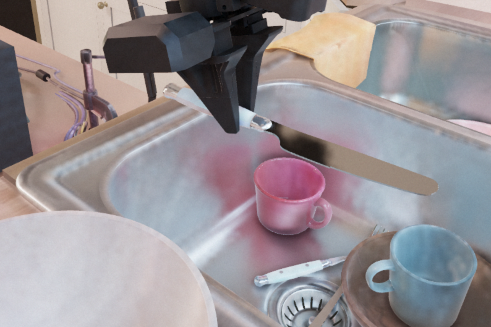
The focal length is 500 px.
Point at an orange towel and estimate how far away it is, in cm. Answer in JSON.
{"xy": [341, 55], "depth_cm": 86.2}
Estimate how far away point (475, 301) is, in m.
0.604
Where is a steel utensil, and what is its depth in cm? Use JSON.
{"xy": [328, 307], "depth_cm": 62.1}
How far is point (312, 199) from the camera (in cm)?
67.4
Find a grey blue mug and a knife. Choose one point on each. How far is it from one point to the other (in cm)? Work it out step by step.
Grey blue mug: at (422, 286), depth ≈ 53.4 cm
Knife: at (291, 139), depth ≈ 36.5 cm
Offset across the image ≈ 22.9 cm
Depth offset = 53.4 − 36.5 = 16.9 cm
Distance = √(offset across the image² + depth offset²) = √(22.9² + 16.9²) = 28.5 cm
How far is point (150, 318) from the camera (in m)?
0.322
